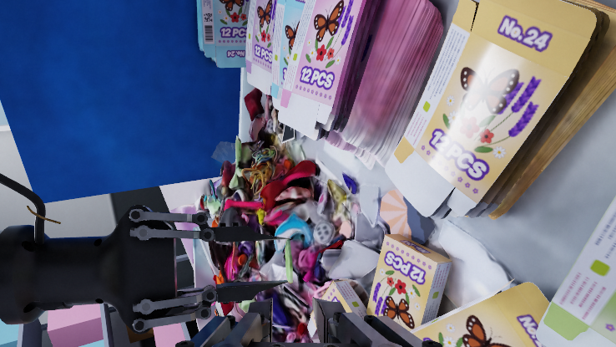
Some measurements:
For alignment with the flattened pink carton at (318, 26), would you move the gripper left or right?
right

my fingertips and the surface at (295, 58), less than 0.1m apart?
No

The flattened pink carton at (318, 26) relative to the end effector axis, up/down, as seen from the wrist camera, in m? Round it.
0.21 up

Starting from the current fingertip position, how should the arm move in the gripper frame to reach the surface at (405, 194), in m? Round it.
0.09 right, 0.06 up and 0.07 forward

